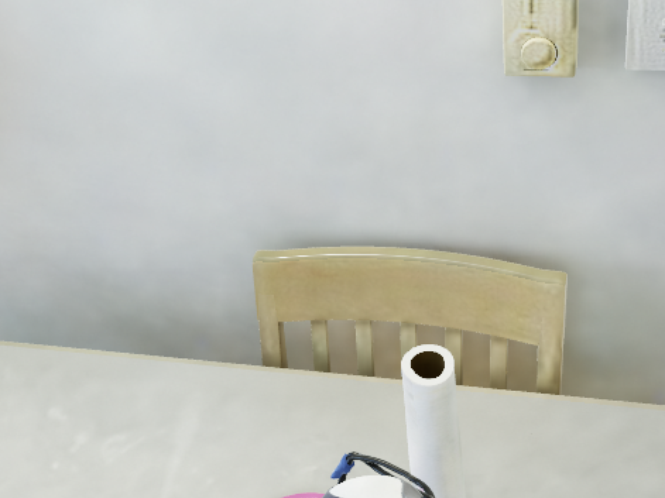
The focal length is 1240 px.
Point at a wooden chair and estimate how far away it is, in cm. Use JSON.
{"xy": [363, 294], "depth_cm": 167.2}
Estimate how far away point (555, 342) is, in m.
1.595
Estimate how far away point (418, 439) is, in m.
1.345
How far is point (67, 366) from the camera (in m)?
1.791
